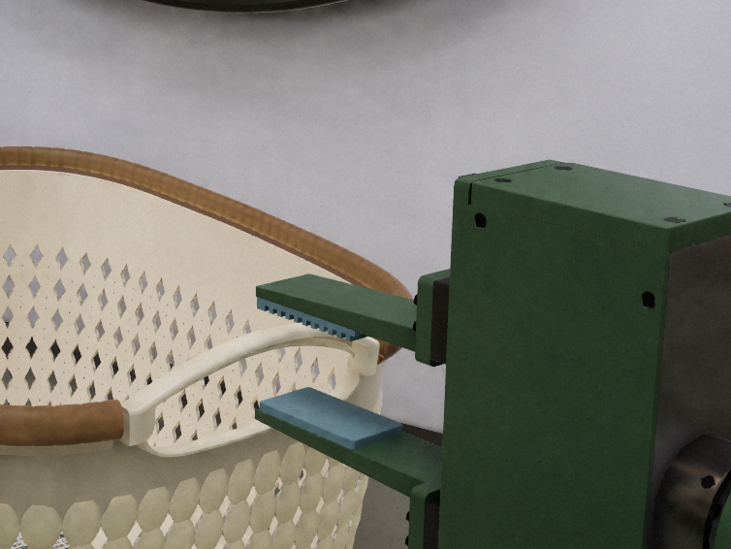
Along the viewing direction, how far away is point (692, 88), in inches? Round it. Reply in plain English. Around 28 in.
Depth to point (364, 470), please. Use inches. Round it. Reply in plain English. Estimated at 20 in.
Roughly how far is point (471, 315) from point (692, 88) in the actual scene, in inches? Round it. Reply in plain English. It comes to 12 in.
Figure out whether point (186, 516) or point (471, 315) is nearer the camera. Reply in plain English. Point (471, 315) is closer.
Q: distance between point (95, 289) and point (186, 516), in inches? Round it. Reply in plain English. About 10 in, straight-line.
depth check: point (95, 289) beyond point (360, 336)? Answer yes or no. Yes
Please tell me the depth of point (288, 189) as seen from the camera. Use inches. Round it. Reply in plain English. I'd say 31 in.
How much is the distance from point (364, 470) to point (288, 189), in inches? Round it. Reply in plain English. Best guess: 12 in.
